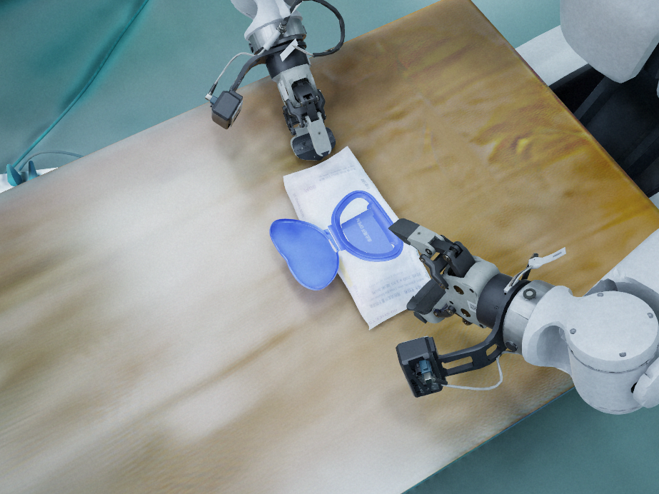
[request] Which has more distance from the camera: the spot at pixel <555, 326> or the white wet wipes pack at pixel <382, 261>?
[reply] The white wet wipes pack at pixel <382, 261>.
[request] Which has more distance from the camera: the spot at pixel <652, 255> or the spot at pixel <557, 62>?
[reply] The spot at pixel <557, 62>.
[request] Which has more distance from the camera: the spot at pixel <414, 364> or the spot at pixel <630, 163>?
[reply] The spot at pixel <630, 163>.
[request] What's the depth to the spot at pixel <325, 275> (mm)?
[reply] Around 883 mm.
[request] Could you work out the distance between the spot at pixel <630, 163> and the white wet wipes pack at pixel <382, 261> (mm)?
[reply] Around 762 mm.
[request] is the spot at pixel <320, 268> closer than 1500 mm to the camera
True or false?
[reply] True.
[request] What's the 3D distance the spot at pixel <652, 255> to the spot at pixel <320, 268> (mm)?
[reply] Around 387 mm.
